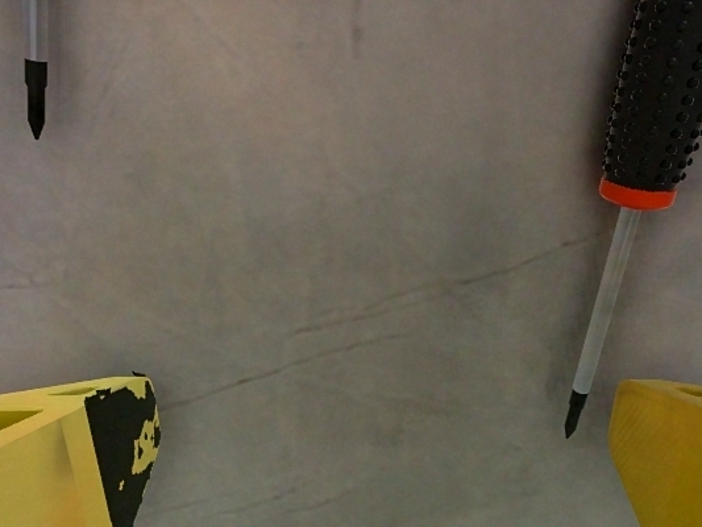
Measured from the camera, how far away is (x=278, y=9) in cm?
8.2

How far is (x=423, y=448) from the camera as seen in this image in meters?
0.12

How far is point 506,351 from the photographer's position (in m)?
0.11

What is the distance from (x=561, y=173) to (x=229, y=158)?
0.06m

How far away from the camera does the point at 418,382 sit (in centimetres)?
10.9

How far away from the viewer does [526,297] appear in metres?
0.10

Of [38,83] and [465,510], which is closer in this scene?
[38,83]

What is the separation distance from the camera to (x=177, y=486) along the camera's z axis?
4.81 inches

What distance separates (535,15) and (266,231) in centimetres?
5.5

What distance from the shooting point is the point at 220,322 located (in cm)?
10.4

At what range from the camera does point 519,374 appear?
0.354 feet

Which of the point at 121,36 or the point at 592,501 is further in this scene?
the point at 592,501

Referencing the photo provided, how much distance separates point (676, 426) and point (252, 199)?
0.07 meters

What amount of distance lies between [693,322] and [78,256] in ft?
0.38

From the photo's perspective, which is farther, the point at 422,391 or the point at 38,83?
the point at 422,391

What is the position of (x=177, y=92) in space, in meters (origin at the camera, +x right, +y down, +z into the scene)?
(-0.028, -0.027, 0.087)

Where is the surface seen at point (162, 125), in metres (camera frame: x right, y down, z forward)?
(-0.031, -0.023, 0.090)
